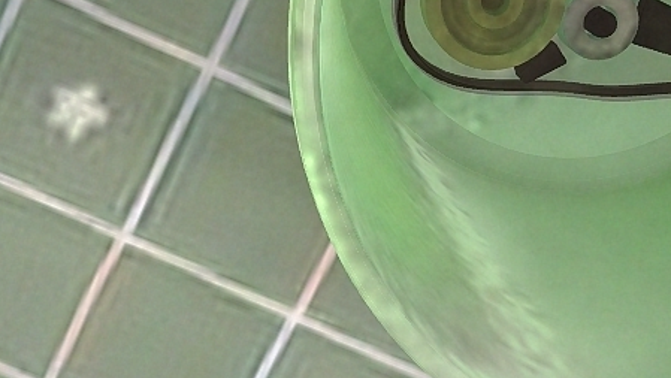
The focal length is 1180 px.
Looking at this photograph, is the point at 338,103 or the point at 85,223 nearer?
the point at 338,103

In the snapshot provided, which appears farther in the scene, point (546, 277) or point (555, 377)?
point (546, 277)

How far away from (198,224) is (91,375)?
5.1 centimetres

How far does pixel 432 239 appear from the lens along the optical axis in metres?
0.23

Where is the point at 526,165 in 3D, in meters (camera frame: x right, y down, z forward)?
(0.048, -0.006, 0.298)

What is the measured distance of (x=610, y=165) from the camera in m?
0.30

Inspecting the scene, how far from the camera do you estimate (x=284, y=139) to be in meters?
0.29

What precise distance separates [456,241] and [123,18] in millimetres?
98

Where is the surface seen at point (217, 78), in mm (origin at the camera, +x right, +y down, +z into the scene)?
(-29, -27, 287)

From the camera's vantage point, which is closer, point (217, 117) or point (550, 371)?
point (550, 371)

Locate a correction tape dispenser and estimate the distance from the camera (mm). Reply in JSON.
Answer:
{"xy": [455, 3], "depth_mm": 268}

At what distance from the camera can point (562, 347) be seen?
0.23 m

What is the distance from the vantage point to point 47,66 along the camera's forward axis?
0.928 ft

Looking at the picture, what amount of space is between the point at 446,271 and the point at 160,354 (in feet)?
0.36

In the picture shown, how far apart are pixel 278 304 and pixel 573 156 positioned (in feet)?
0.28

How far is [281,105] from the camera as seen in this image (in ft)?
0.95

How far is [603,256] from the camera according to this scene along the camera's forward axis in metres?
0.27

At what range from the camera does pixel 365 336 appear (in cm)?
31.2
